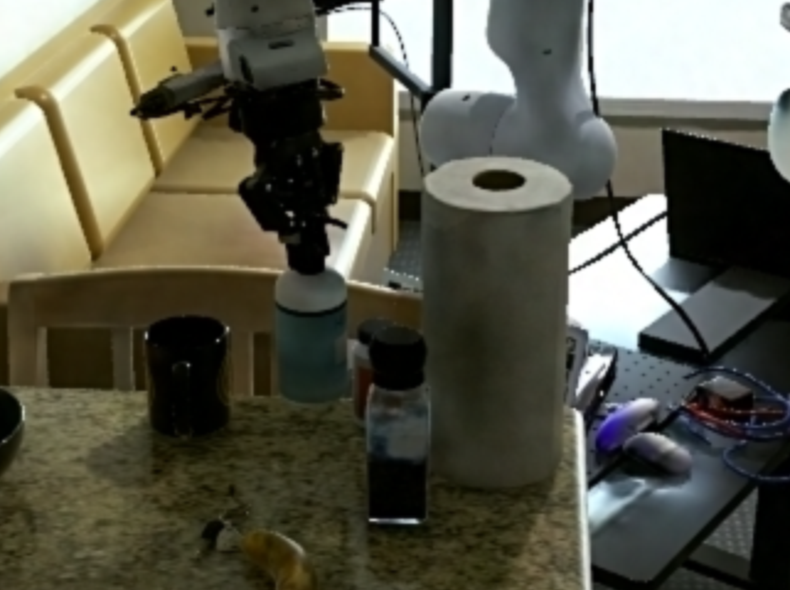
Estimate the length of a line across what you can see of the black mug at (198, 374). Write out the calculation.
Real span ≈ 8.3 cm
Endpoints: (145, 378), (230, 373)
Span in the image = √((230 − 145)² + (378 − 373)²) = 85 px
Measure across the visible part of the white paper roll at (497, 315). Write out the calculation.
Real span ≈ 31.0 cm
Endpoints: (497, 157), (497, 489)
Span in the image = 489 − 157 = 332 px
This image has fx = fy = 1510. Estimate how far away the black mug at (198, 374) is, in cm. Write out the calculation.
Depth = focal length × real span / span in the image = 1510 × 8.3 / 85 = 147.4 cm
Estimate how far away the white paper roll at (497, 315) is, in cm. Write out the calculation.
Depth = focal length × real span / span in the image = 1510 × 31.0 / 332 = 141.0 cm
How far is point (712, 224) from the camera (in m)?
2.472
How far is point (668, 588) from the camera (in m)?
2.974
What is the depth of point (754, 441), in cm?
194.7
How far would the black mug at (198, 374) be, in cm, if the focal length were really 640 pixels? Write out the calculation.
Depth = focal length × real span / span in the image = 640 × 8.3 / 85 = 62.5 cm
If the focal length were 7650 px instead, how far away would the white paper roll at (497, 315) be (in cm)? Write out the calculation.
Depth = focal length × real span / span in the image = 7650 × 31.0 / 332 = 714.3 cm
